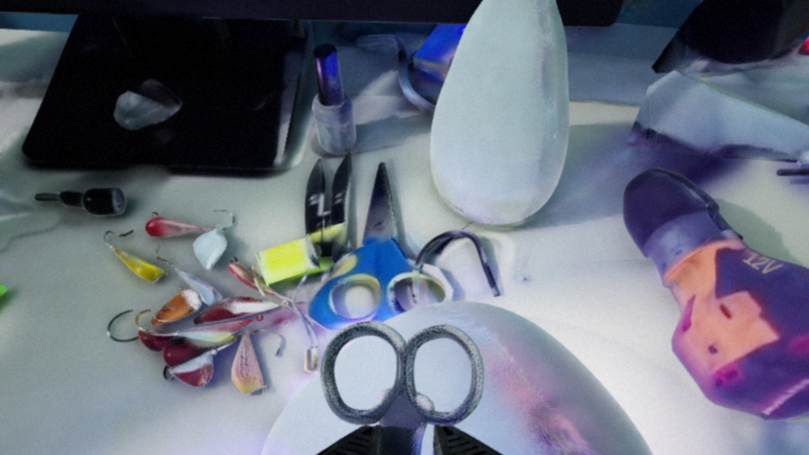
Prompt: Which way and how far, horizontally and vertically, to line the fingers up with the white bottle at (494, 123)? A rough figure will do. Don't use digits.
Response: right by five centimetres / up by six centimetres

Prompt: How far is the white bottle at (494, 123) in front of your fingers, counting only the direction they point? A rough figure will do. Don't use digits.
Response: eighteen centimetres

